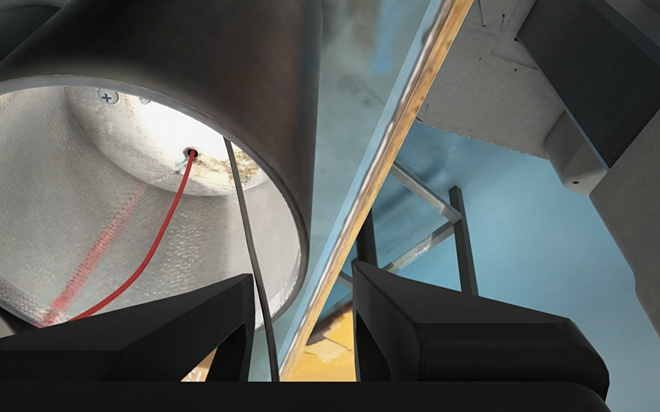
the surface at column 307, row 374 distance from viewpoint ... 90.4 cm
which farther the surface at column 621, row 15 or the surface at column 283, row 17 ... The surface at column 621, row 15
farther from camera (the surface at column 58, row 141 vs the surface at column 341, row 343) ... The surface at column 341, row 343
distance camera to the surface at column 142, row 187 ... 20.9 cm
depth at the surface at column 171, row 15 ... 12.9 cm
